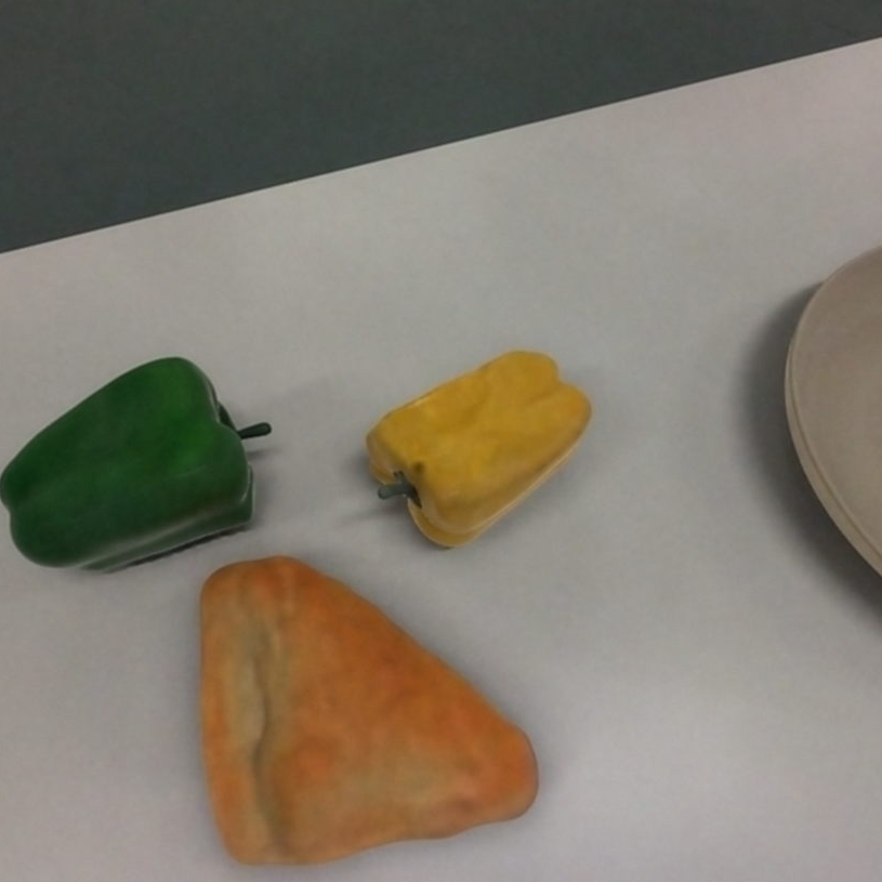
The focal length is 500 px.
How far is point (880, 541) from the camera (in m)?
0.212
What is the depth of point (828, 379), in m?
0.244
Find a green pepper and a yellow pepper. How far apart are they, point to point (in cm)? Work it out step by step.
Green pepper: at (166, 488), depth ≈ 17.0 cm
Yellow pepper: at (472, 439), depth ≈ 18.2 cm
Gap in the image plane ≈ 10.8 cm
Depth gap = 18.2 - 17.0 = 1.2 cm
Total distance = √(gap in the image plane² + depth gap²) = √(10.8² + 1.2²) = 10.9 cm
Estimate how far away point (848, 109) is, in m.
0.328
